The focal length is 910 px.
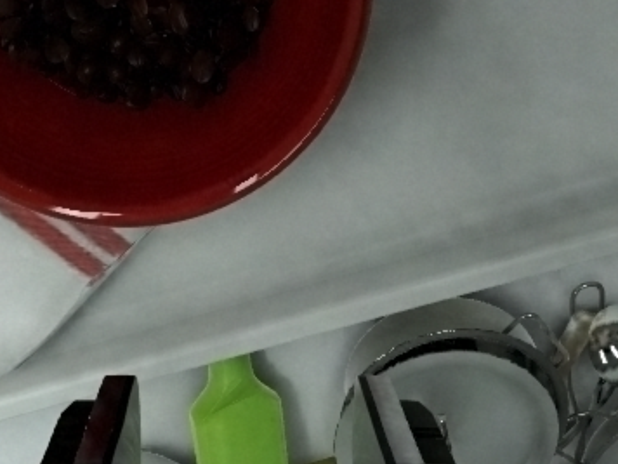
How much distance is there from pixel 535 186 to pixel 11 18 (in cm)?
21.9

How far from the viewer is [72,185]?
1.062 ft

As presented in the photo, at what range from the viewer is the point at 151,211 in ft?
1.056

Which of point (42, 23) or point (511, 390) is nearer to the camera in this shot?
point (42, 23)

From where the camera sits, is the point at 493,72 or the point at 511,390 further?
the point at 511,390

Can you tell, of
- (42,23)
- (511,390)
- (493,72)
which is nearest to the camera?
(42,23)

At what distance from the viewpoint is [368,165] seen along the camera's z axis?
38.1 cm

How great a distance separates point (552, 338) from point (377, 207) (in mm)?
91

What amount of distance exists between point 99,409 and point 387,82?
0.232m

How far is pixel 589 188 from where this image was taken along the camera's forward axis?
39.0 cm

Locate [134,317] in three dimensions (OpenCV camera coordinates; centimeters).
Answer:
(-7.9, 3.8, 40.6)

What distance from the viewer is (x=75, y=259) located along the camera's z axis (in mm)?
384

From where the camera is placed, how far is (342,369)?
1.433 ft

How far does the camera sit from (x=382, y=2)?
0.350 m

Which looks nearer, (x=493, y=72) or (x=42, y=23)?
(x=42, y=23)

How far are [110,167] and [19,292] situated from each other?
8.8 cm

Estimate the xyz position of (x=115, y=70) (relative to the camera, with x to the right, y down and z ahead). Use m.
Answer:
(-0.072, -0.060, 0.337)

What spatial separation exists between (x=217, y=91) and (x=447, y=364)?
0.495 feet

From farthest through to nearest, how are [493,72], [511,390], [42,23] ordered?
[511,390], [493,72], [42,23]

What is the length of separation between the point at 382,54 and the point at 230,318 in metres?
0.128

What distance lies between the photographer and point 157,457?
44.7cm

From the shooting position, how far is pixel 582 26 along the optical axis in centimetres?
35.9

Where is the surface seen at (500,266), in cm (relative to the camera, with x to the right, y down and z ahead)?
(7.8, 1.5, 38.0)
